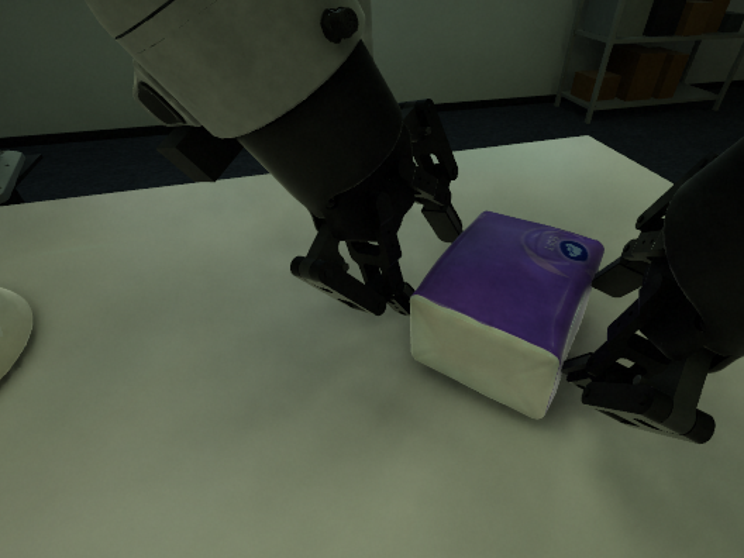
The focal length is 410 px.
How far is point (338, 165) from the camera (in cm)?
18.5
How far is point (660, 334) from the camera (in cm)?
16.8
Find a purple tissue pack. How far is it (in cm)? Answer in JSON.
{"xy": [479, 326], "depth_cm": 22.9}
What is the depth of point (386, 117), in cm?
19.1
